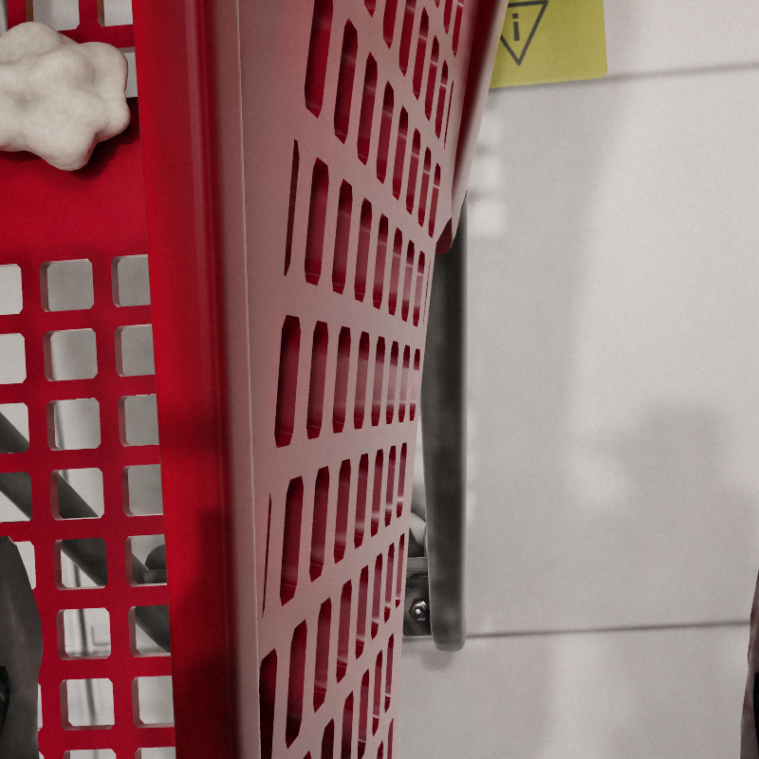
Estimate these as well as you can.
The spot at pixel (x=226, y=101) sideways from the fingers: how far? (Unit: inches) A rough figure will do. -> left 1 inch
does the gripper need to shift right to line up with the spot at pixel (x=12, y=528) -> nope
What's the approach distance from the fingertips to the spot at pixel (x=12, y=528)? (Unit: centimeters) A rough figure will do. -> 23 centimeters
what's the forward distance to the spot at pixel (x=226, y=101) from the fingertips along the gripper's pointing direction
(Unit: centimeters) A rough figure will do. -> 6 centimeters
